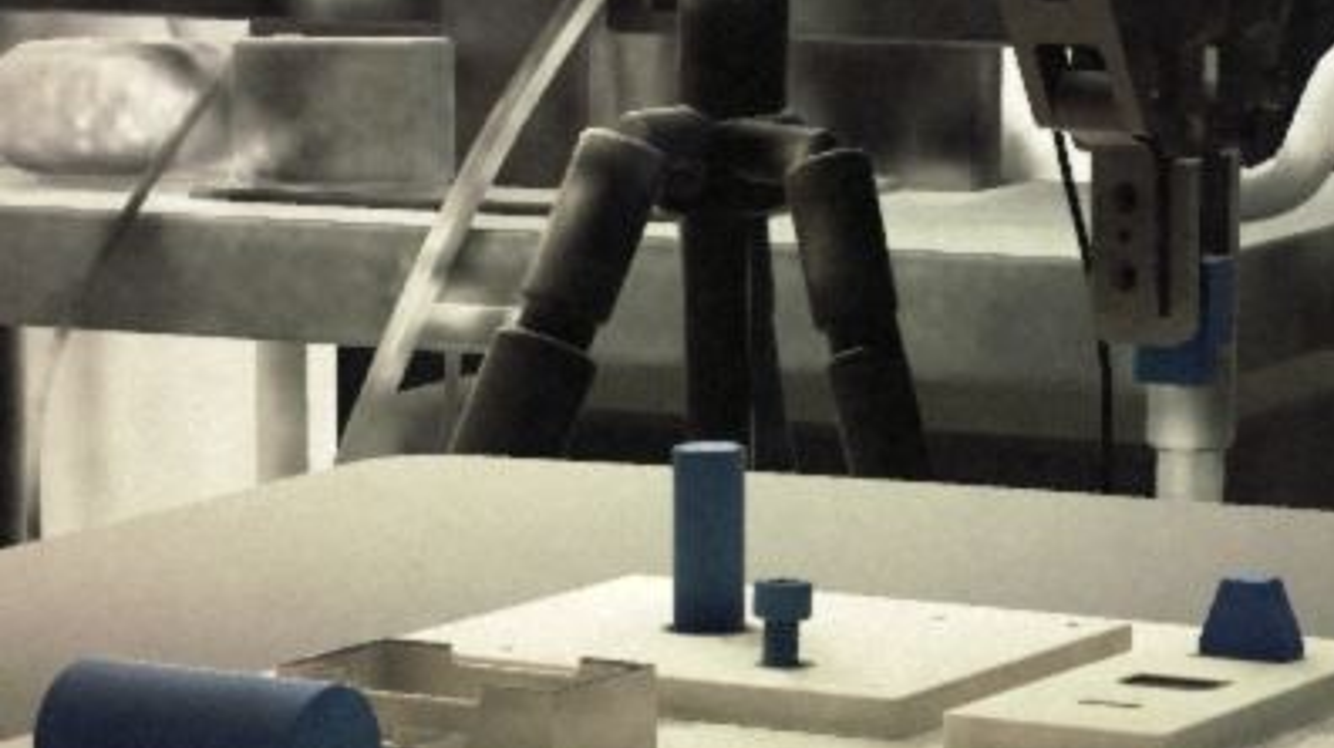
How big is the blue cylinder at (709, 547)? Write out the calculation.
True span ≈ 4.2 cm
Endpoints: (709, 442), (709, 636)
Span in the image = 636 - 442 = 194 px
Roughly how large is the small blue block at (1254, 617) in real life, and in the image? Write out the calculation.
True span ≈ 1.9 cm
Endpoints: (1209, 613), (1296, 621)
Span in the image = √((1296 - 1209)² + (621 - 613)²) = 87 px
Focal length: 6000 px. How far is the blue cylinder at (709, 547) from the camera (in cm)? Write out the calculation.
Depth = focal length × true span / span in the image = 6000 × 4.2 / 194 = 129.9 cm
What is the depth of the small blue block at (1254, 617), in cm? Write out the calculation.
Depth = focal length × true span / span in the image = 6000 × 1.9 / 87 = 131.0 cm
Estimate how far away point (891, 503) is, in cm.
160.8
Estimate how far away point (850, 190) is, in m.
1.777
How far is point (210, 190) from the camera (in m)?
2.770
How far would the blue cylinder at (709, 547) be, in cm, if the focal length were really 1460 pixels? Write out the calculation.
Depth = focal length × true span / span in the image = 1460 × 4.2 / 194 = 31.6 cm
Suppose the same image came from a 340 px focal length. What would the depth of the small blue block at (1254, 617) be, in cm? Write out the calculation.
Depth = focal length × true span / span in the image = 340 × 1.9 / 87 = 7.4 cm
